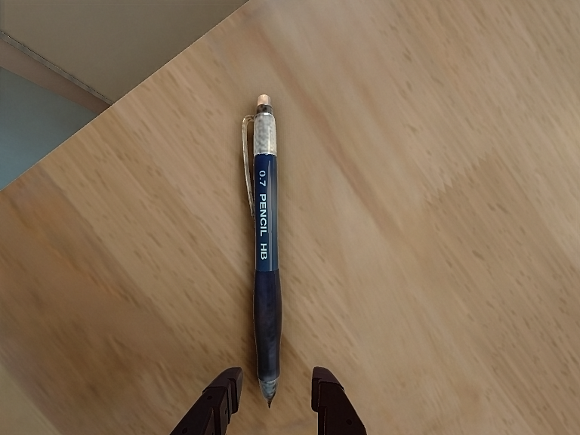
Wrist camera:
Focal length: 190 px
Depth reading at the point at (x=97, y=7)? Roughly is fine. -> approximately 21 inches
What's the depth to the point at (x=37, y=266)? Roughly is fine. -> approximately 4 inches
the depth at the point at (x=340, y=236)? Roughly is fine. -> approximately 4 inches
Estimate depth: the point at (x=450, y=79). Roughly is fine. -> approximately 4 inches
